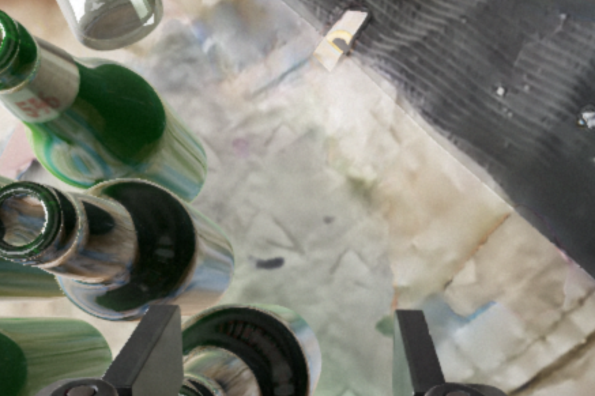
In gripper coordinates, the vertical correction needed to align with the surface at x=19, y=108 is 4.4 centimetres up.
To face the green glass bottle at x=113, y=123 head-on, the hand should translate 9.2 centimetres left and 3.1 centimetres up.
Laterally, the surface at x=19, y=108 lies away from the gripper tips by 11.3 centimetres left.
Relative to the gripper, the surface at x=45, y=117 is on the left.
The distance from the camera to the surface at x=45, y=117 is 26.6 centimetres.
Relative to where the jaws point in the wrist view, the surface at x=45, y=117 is 3.9 centimetres up.
